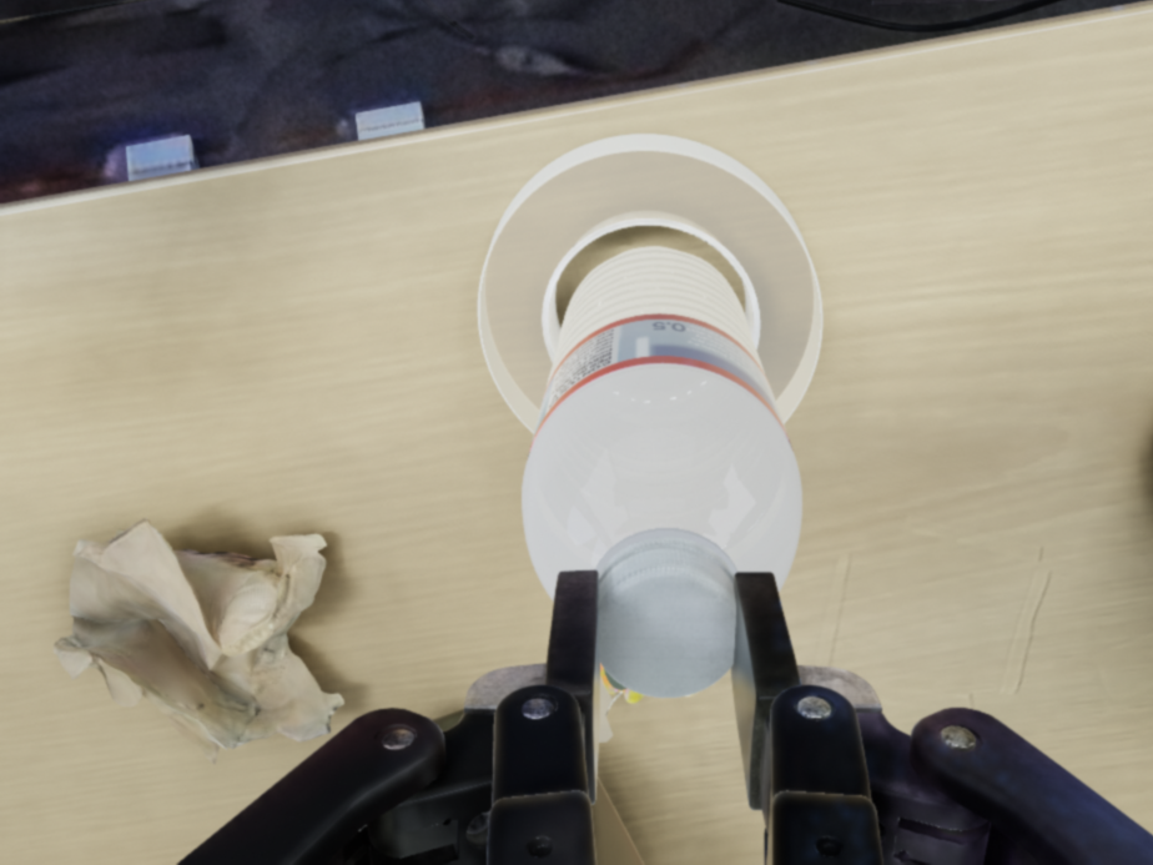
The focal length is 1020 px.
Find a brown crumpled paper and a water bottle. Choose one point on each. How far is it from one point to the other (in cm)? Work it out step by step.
Brown crumpled paper: at (225, 612), depth ~ 40.3 cm
Water bottle: at (704, 464), depth ~ 20.1 cm
Offset in the image plane ~ 19.1 cm
Depth offset = 40.3 - 20.1 = 20.2 cm
Straight-line distance = sqrt(offset in the image plane**2 + depth offset**2) = sqrt(19.1**2 + 20.2**2) = 27.8 cm
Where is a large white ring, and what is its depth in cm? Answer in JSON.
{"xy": [513, 323], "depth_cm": 37.9}
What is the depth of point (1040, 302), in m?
0.407
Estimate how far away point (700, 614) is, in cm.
18.0
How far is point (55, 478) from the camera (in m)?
0.434
